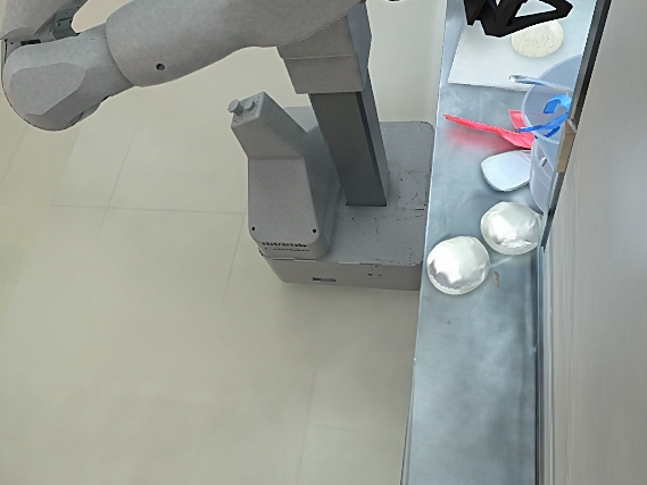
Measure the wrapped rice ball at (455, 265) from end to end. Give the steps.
True size ≈ 9.7 cm
Edges: (428, 275), (488, 255)
Apparent size = √((488 − 428)² + (275 − 255)²) = 63 px
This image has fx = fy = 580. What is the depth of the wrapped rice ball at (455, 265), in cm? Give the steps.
Depth = focal length × true size / apparent size = 580 × 9.7 / 63 = 89.3 cm
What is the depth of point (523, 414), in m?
0.824
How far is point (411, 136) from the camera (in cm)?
181.0
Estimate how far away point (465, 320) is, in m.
0.908
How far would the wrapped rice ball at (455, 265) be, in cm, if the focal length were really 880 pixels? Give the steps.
Depth = focal length × true size / apparent size = 880 × 9.7 / 63 = 135.5 cm
